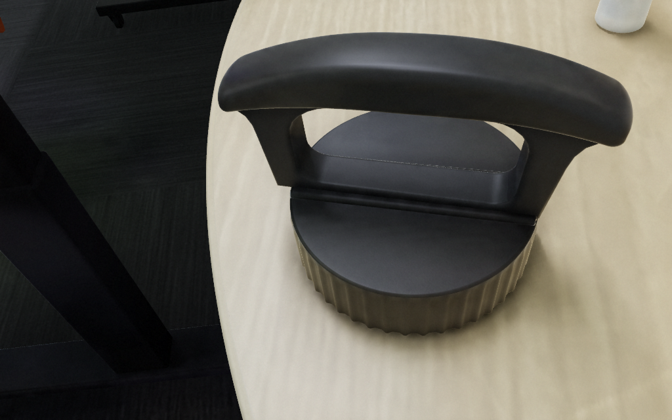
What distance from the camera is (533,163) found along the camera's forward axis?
0.407 ft

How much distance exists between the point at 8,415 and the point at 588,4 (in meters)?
0.969

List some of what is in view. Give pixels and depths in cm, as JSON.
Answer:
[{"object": "black bottle cap", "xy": [390, 191], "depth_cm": 14.5}]

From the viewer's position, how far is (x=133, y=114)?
1279 mm

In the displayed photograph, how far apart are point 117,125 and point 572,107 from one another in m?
1.290

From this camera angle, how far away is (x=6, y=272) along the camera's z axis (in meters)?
1.026

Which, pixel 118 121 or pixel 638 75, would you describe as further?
pixel 118 121

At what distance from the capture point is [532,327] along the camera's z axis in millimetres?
143

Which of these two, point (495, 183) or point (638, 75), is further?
point (638, 75)

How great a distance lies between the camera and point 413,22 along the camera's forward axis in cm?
23.3

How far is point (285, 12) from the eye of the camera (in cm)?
24.8

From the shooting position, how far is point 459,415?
0.131m

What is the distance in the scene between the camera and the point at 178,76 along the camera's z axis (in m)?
1.354

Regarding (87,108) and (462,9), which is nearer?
(462,9)

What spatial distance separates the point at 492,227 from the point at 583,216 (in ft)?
0.138

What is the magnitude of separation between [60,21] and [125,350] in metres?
1.232

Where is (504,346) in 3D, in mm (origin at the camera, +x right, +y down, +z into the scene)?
(44, 35, 141)

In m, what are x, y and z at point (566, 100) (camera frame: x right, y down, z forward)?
(0.045, -0.022, 0.107)
